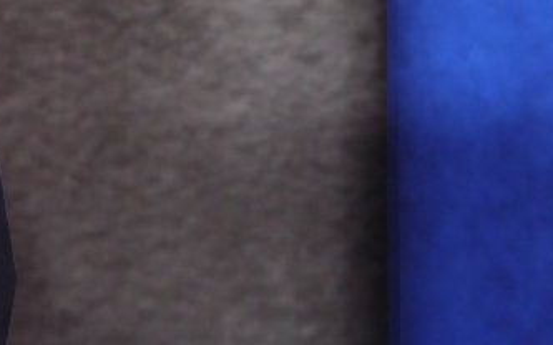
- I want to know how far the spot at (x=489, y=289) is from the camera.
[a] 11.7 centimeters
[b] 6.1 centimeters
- a
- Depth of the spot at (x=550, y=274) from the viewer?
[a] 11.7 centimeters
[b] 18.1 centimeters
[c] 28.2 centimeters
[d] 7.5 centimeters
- a
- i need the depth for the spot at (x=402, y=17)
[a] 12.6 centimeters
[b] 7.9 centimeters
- a
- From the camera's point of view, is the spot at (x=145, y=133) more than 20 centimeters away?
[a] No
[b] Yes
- a
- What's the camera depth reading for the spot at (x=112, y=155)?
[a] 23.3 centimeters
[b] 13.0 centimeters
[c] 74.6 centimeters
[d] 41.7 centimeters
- b
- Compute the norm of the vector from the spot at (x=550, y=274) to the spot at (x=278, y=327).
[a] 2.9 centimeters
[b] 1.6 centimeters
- a
